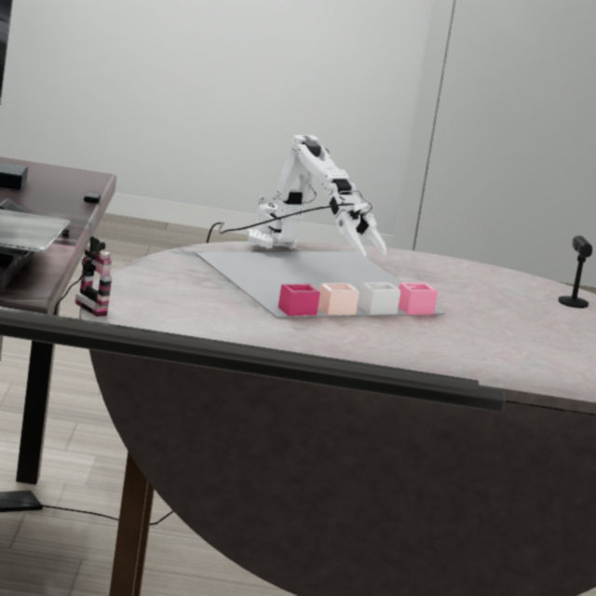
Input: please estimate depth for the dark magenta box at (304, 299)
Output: approx. 4.45 metres
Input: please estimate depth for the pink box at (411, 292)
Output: approx. 4.56 metres
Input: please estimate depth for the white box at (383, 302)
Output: approx. 4.54 metres
